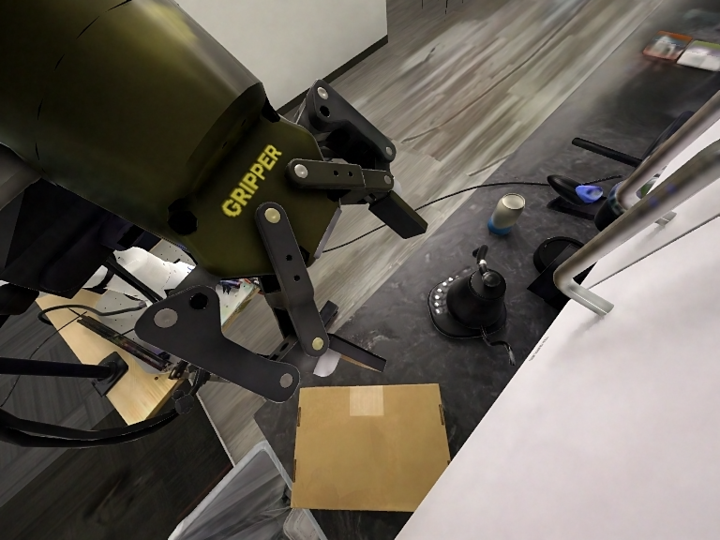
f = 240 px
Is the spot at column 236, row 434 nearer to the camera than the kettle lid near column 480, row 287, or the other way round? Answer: The kettle lid near column 480, row 287
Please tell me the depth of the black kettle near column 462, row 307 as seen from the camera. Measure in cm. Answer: 57.7 cm
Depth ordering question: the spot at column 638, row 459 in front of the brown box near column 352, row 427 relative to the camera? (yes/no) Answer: Yes
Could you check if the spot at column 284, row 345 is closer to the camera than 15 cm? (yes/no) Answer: Yes
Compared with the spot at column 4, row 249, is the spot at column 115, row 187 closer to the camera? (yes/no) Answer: Yes
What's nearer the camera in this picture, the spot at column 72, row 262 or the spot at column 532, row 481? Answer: The spot at column 532, row 481
